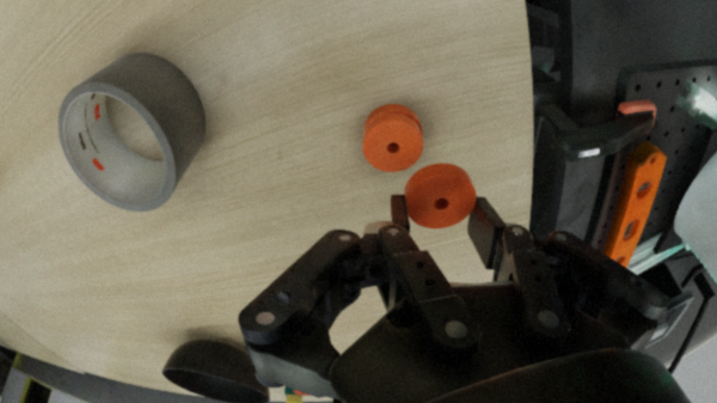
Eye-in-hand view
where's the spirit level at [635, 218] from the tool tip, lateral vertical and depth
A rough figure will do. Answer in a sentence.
The end effector reaches the spirit level at [635, 218] with its fingertips after moving 0.22 m right, 0.04 m down and 0.07 m forward.
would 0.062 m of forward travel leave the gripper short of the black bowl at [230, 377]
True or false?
true
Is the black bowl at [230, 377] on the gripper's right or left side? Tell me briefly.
The black bowl at [230, 377] lies to the gripper's left.
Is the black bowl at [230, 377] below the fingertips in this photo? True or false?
True.
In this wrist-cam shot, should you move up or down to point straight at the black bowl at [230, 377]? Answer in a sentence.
As shown by the wrist cam, the gripper reaches the black bowl at [230, 377] in aim by moving down.
